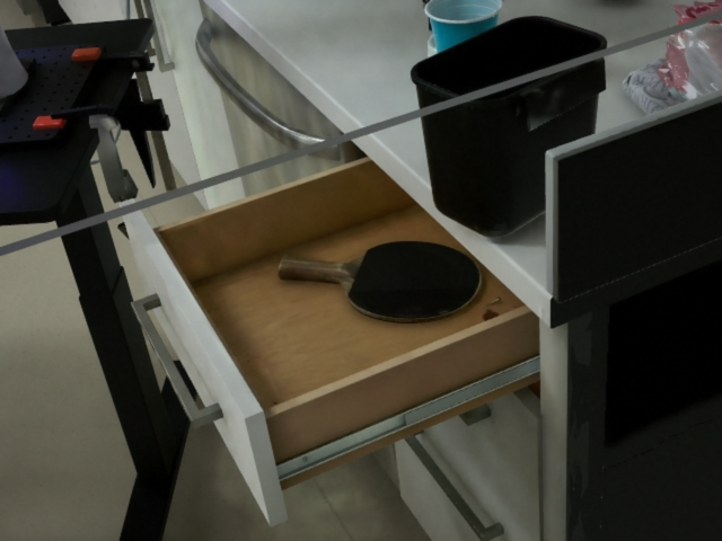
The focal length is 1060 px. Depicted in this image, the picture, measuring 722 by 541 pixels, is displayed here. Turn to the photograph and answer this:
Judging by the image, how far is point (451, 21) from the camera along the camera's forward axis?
4.099ft

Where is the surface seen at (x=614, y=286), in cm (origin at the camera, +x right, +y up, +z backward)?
(24.6, -1.6, -102.7)

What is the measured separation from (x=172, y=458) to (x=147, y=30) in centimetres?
78.8

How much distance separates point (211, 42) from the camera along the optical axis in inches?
74.13

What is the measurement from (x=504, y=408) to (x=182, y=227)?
0.453 meters

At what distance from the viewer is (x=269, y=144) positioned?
5.829ft

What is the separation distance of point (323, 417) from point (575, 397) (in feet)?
0.861

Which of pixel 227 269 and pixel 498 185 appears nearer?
pixel 498 185

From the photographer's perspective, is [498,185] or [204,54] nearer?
[498,185]

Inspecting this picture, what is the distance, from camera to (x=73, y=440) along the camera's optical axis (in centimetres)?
217.0

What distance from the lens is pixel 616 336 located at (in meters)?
1.071

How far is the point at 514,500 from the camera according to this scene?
1.304 metres

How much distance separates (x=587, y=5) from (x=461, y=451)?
667mm

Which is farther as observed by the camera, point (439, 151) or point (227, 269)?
point (227, 269)

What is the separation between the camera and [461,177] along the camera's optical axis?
1.046 metres

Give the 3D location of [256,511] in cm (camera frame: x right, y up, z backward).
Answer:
(-19.4, -44.8, -196.1)

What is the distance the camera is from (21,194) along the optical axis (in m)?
1.308
